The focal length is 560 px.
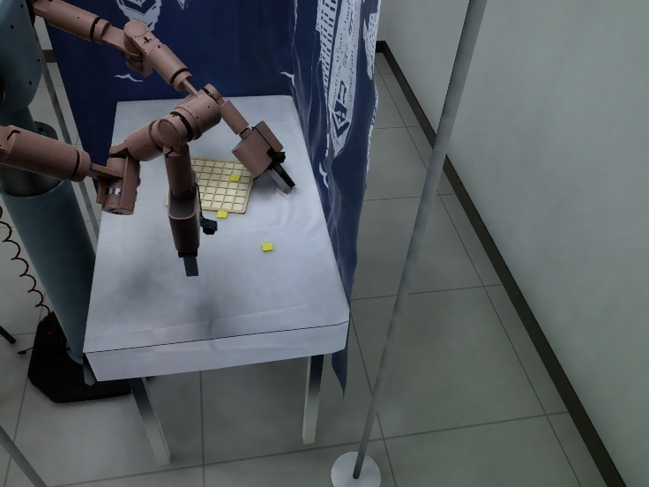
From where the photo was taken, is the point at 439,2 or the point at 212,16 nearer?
the point at 212,16

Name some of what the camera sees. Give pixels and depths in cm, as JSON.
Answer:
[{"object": "dark blue curtain", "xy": [325, 64], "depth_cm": 114.7}]

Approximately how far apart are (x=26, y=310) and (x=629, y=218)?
2143 mm

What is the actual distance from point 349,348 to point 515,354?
0.64 meters

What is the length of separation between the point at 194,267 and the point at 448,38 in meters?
2.12

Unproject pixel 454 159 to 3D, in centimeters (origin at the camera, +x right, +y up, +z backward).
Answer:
(65.7, 42.5, -282.1)

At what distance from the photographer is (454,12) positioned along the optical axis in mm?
2678

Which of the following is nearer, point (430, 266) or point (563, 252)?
point (563, 252)

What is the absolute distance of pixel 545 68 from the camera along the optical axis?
1.98 metres

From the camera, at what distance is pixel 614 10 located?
162.5cm

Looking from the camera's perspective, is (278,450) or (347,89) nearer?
(347,89)

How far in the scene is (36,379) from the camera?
1.92 metres

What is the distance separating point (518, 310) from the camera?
2294 millimetres

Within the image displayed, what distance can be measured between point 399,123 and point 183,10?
1742mm

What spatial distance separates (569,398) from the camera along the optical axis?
1.99 metres

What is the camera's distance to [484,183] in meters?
2.52

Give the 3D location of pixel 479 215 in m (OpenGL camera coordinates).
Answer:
(0.718, 0.129, -2.591)

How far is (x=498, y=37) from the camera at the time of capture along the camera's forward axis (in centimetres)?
228.8
